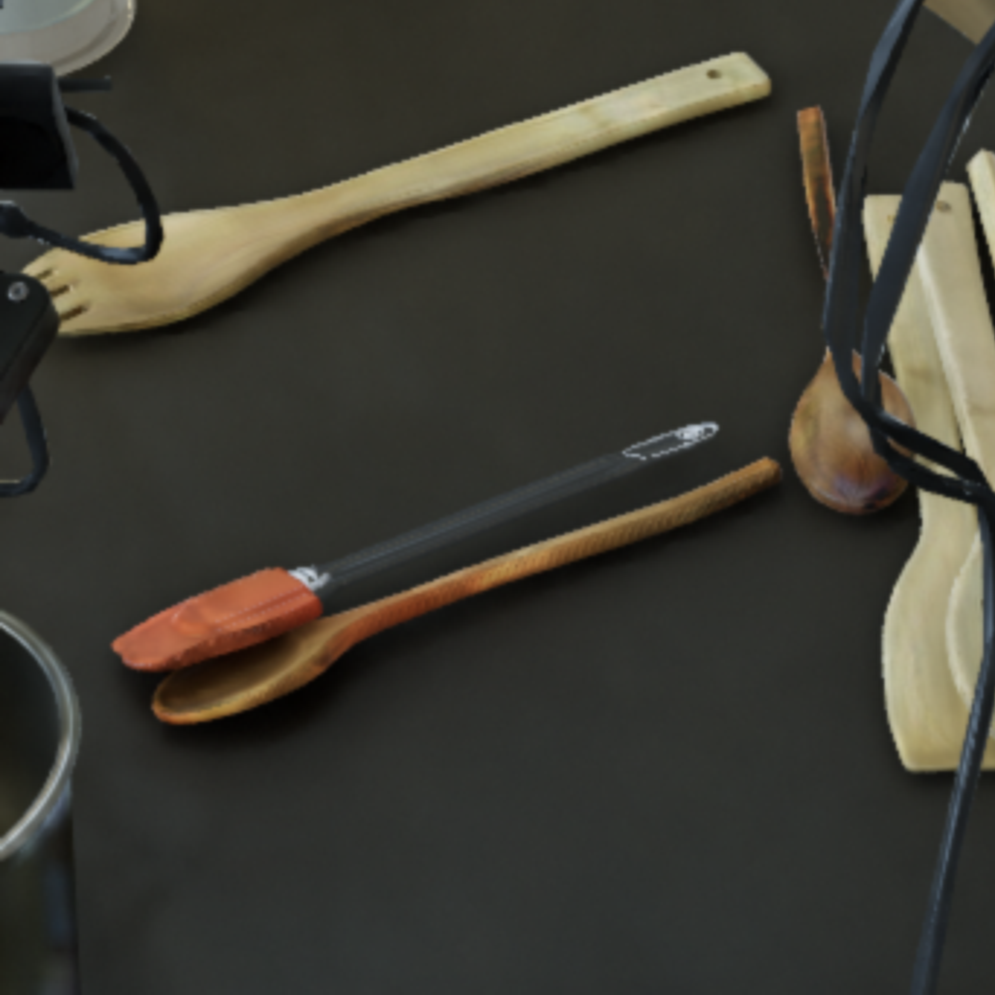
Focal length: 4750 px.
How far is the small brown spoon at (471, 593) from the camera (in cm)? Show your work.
Physical size ≈ 22.4 cm
Opposite edges: (154, 710), (773, 484)
Apparent size = sqrt((773 - 154)^2 + (710 - 484)^2) = 659 px
Distance = focal length * physical size / apparent size = 4750 * 22.4 / 659 = 161.5 cm
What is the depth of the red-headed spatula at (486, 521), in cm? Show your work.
Physical size ≈ 21.9 cm
Opposite edges: (122, 658), (715, 436)
Apparent size = sqrt((715 - 122)^2 + (658 - 436)^2) = 633 px
Distance = focal length * physical size / apparent size = 4750 * 21.9 / 633 = 164.3 cm
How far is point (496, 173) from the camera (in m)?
1.740
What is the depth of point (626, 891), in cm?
146.0
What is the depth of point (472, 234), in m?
1.722
